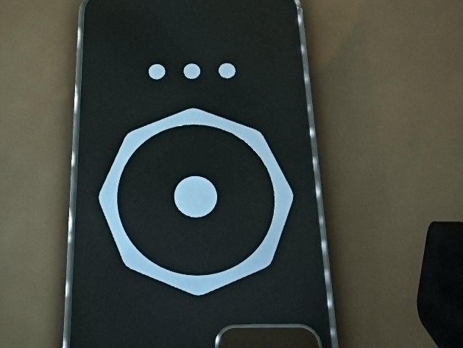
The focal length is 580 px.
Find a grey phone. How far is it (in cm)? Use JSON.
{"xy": [223, 113], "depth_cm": 17.9}
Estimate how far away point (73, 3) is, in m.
0.21
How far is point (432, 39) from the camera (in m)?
0.20
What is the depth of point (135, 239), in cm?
16.6
